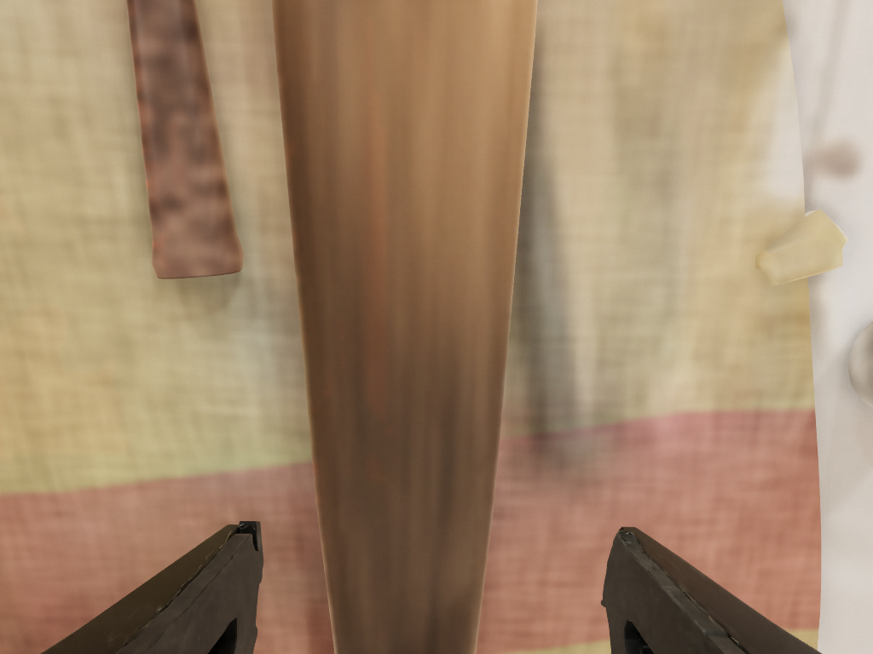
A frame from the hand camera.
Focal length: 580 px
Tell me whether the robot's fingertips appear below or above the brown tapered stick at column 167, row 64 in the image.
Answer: below
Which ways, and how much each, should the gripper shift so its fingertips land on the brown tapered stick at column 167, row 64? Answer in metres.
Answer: 0.048 left; 0.074 up; 0.044 forward
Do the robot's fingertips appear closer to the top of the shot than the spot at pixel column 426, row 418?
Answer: no
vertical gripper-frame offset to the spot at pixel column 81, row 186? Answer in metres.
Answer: 0.050 up
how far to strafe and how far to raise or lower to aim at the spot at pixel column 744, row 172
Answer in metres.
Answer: 0.066 right; 0.053 up
